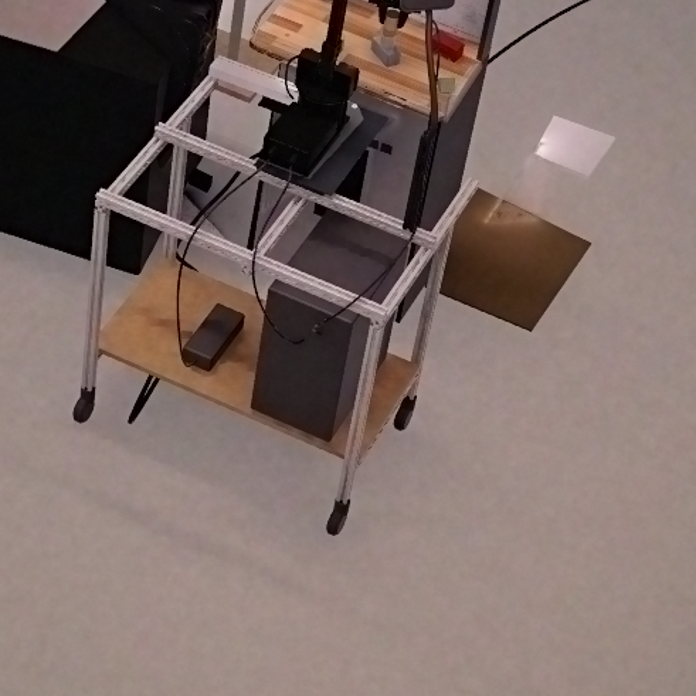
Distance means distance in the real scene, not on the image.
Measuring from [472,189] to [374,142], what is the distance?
0.975 feet

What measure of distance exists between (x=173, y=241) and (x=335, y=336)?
0.554m

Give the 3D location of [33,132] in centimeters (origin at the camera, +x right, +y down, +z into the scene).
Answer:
(-60.2, -41.2, 438.3)

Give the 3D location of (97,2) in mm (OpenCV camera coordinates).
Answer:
(-478, -658, 4355)

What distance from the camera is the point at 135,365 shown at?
13.600 ft

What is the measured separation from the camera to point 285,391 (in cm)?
403.0

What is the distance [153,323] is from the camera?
4221mm

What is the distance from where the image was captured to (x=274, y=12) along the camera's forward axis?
4329 mm

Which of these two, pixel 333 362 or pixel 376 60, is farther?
pixel 376 60

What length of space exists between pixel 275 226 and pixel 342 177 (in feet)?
0.504

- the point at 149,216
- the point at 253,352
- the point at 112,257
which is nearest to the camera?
the point at 149,216

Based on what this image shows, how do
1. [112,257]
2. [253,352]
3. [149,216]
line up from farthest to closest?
[112,257]
[253,352]
[149,216]

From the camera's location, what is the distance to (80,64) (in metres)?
4.235

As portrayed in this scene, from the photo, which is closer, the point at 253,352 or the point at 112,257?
the point at 253,352

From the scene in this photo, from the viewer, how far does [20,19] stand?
4.287 metres

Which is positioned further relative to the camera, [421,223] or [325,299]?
[421,223]

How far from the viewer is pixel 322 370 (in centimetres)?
395.7

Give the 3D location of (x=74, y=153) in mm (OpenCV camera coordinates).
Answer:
(-524, -372, 4387)

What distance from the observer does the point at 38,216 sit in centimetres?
452.7

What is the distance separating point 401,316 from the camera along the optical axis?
455.3 cm

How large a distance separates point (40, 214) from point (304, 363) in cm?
82.2

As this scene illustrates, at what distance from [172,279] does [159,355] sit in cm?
20.1

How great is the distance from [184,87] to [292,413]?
684 mm
